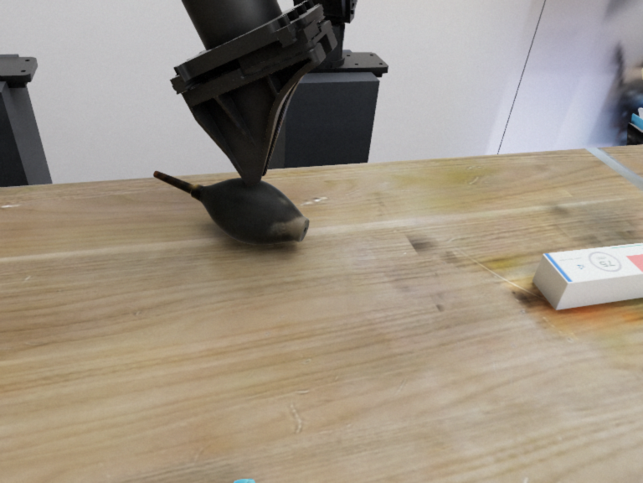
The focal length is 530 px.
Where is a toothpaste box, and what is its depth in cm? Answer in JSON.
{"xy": [616, 280], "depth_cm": 40.7}
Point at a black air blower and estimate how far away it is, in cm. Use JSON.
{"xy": [245, 215], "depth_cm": 41.4}
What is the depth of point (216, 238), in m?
0.45
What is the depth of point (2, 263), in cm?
40.5
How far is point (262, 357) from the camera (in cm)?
35.2
